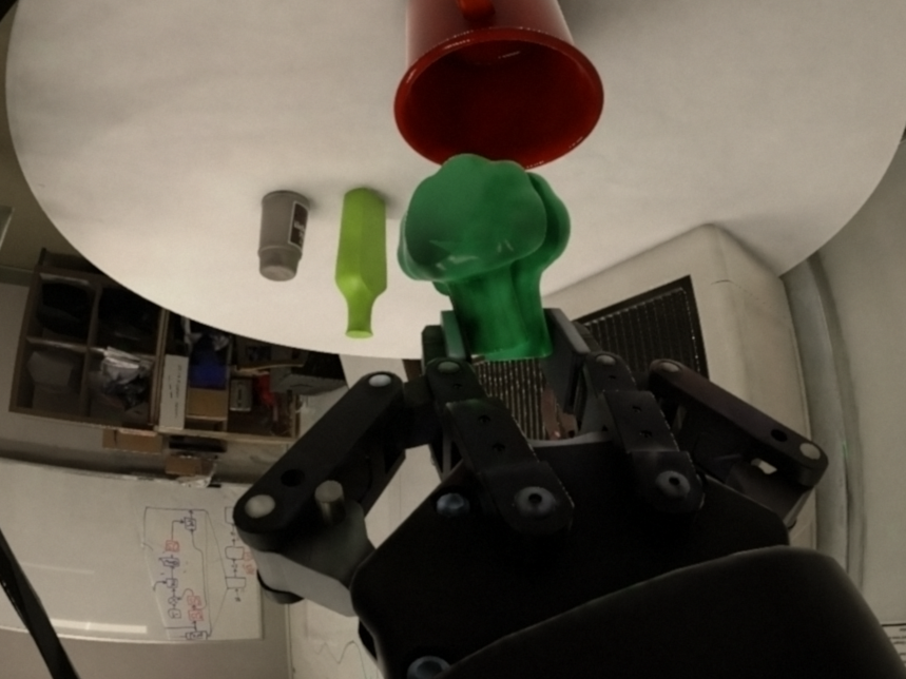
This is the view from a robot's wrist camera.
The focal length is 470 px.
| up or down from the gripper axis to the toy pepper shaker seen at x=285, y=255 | Down |
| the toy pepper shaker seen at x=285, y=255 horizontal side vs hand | Left |
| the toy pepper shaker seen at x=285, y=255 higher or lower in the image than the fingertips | Higher |
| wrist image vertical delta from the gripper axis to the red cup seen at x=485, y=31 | Up: 11 centimetres |
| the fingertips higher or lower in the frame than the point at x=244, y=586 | Higher |
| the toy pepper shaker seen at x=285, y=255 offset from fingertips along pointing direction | 20 centimetres |
